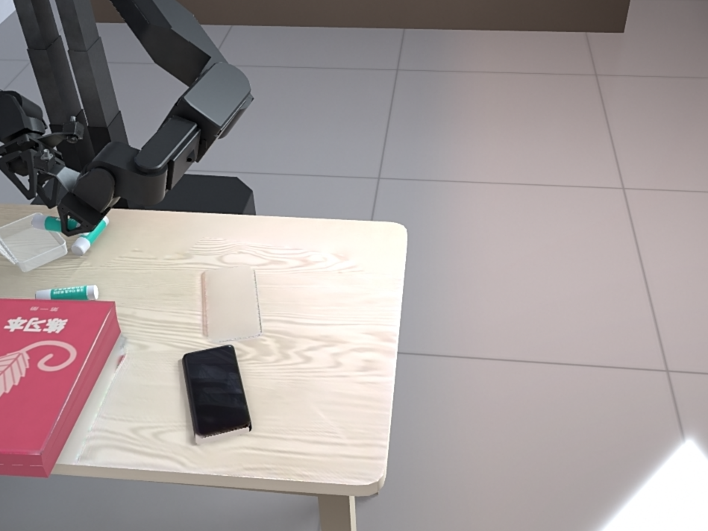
The depth at the clear plastic box at [21, 237] is 147 cm.
A string stretched from the black phone at [217, 376] to the spot at pixel [72, 339] would measure 22 cm.
The distance from the camera to the spot at pixel [178, 117] is 129 cm.
In this image, the depth of the black phone at [217, 376] is roughly 118 cm.
The estimated depth of the spot at pixel [72, 339] from the camera is 118 cm.
